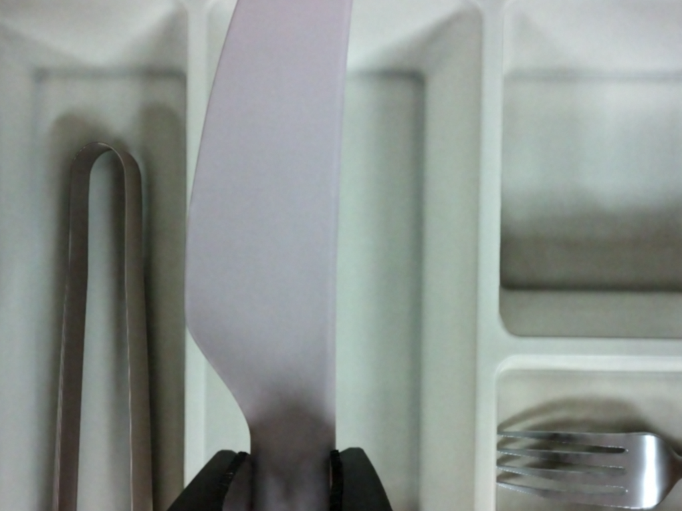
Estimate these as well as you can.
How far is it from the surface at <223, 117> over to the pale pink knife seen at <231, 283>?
Around 2.4 cm.

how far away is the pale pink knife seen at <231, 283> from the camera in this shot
That's 10.0 cm.

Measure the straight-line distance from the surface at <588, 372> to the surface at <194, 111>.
Around 15.7 cm, point to point.

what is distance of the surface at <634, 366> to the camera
I'd estimate 22.7 cm.

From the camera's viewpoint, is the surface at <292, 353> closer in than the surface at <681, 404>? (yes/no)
yes

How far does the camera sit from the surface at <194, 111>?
Maybe 19.9 cm.

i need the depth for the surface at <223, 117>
Around 10.2 cm.

